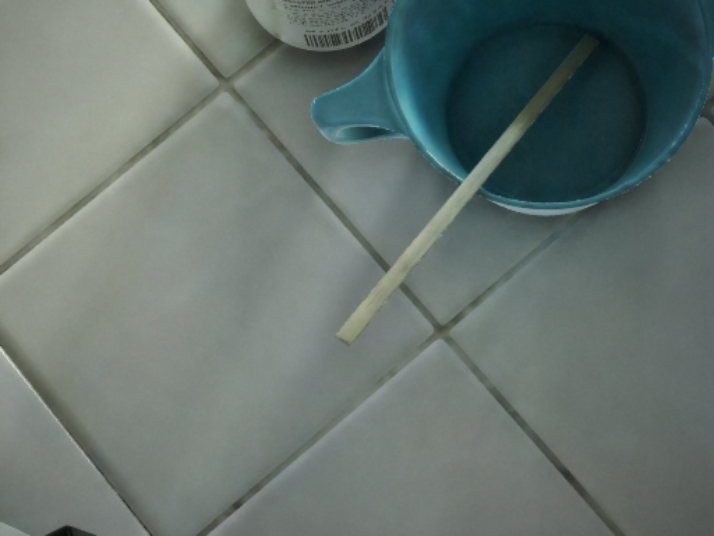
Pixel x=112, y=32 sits 26.1 inches from the camera.
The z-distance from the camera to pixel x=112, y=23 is 26.1 inches.
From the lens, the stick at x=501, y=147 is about 22.9 inches away.
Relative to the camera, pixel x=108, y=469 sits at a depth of 24.7 inches.
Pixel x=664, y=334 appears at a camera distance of 24.4 inches.
